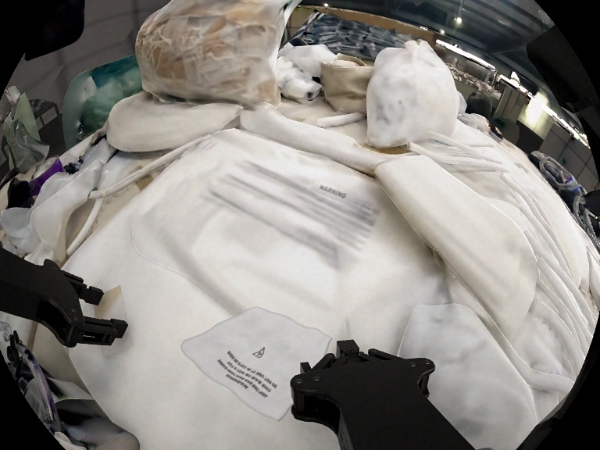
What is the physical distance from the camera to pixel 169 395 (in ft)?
0.432

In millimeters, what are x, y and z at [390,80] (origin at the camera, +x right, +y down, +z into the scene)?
(190, -305, 376)

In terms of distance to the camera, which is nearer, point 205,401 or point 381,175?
point 205,401

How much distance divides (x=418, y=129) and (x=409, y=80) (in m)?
0.107

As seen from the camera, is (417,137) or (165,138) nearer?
(165,138)

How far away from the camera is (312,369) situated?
0.403 ft

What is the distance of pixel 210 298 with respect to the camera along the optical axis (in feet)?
0.652

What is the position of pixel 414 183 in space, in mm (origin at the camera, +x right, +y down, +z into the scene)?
(142, -52, 250)

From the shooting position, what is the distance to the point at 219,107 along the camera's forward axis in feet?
1.282

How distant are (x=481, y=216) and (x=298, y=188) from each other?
0.266m

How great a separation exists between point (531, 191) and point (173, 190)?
0.848 meters

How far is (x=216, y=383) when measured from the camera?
0.148 m

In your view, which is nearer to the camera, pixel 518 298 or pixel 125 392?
pixel 125 392

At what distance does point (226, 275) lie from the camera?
21.9 centimetres

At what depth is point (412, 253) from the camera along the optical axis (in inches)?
9.82

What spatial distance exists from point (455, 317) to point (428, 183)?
6.72 inches

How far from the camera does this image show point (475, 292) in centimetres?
17.5

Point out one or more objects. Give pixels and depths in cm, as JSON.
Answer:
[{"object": "white elongated sheet", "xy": [476, 226], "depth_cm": 21.6}, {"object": "off-white tube", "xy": [526, 212], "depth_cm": 26.3}, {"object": "small printed plastic bag", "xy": [245, 359], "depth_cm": 16.0}]
